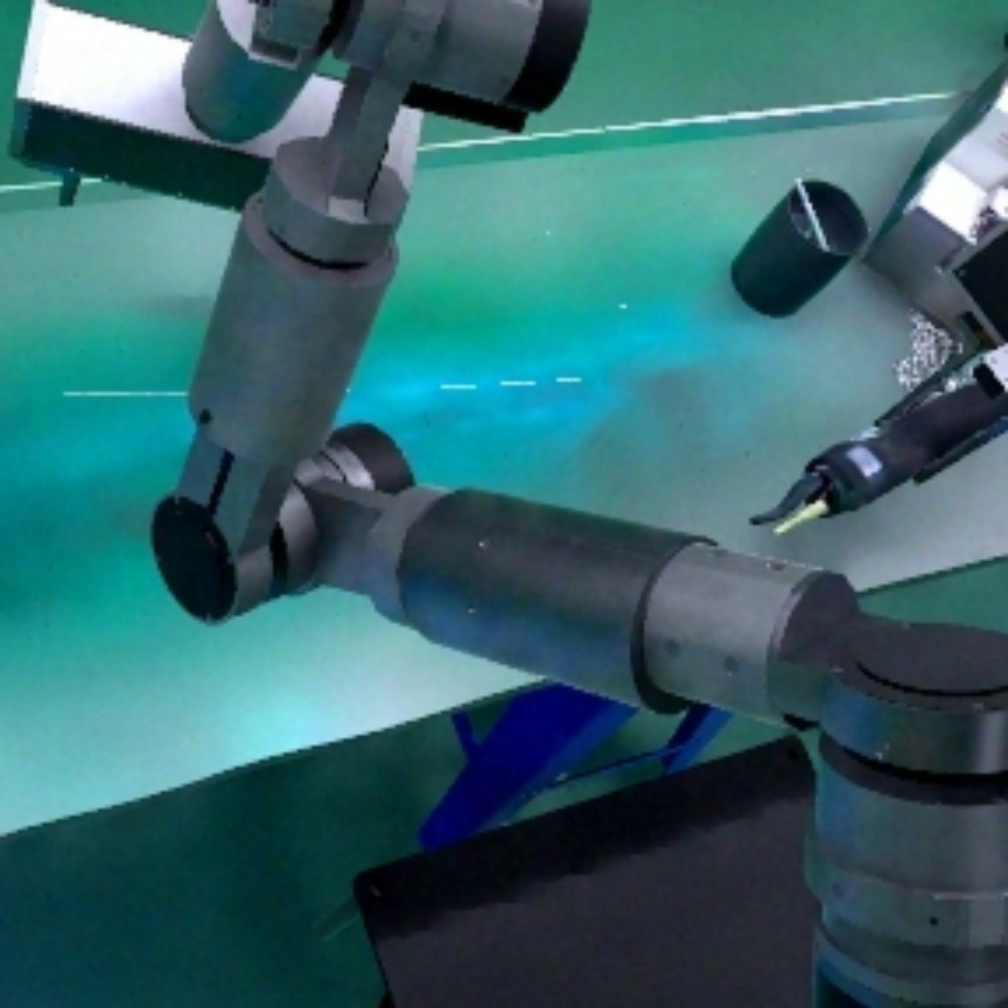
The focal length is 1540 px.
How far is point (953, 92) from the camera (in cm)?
142.1
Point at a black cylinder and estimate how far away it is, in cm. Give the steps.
Pixel: (757, 274)
Edge pixels: (745, 301), (850, 196)
Size in pixels = √((850 - 745)² + (301 - 196)²) = 148 px
Physical size ≈ 11.0 cm
Depth = focal length · physical size / size in pixels = 1540 · 11.0 / 148 = 114.5 cm
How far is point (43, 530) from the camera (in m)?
0.939
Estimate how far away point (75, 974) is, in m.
1.550
